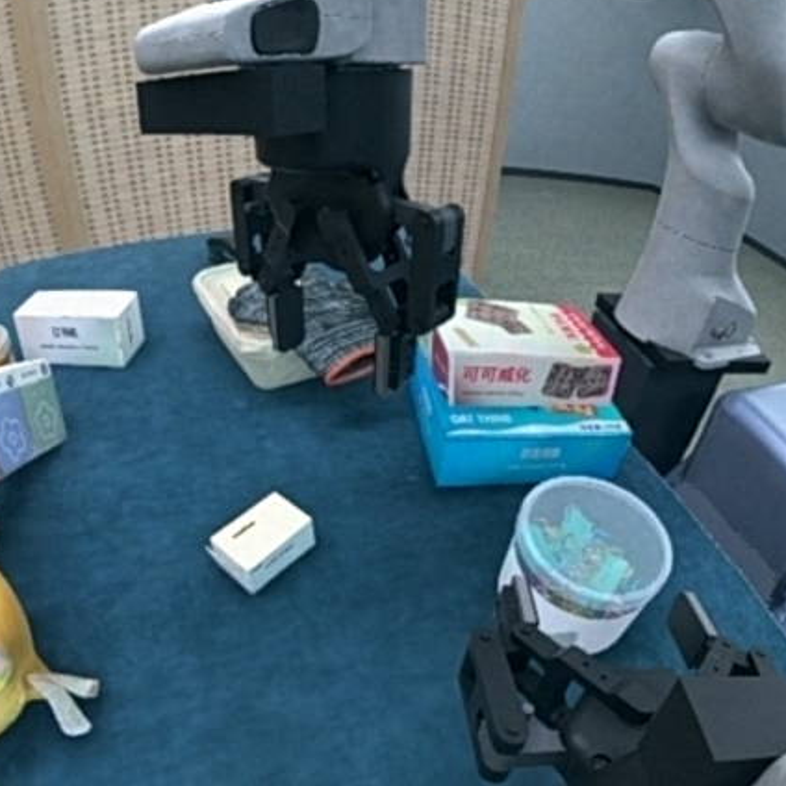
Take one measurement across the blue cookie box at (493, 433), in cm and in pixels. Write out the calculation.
Physical size ≈ 17.8 cm
Opposite edges: (417, 410), (615, 471)
Apparent size = √((615 - 417)² + (471 - 410)²) = 207 px
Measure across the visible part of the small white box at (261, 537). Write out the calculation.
Physical size ≈ 4.4 cm
Opposite edges: (243, 515), (284, 567)
Apparent size = √((284 - 243)² + (567 - 515)²) = 66 px
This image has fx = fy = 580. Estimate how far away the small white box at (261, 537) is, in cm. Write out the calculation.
Distance = focal length × physical size / apparent size = 580 × 4.4 / 66 = 38.7 cm
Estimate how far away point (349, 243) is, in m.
0.25
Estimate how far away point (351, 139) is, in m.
0.22
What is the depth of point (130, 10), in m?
0.78
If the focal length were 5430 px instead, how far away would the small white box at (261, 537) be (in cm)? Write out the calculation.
Distance = focal length × physical size / apparent size = 5430 × 4.4 / 66 = 362.0 cm
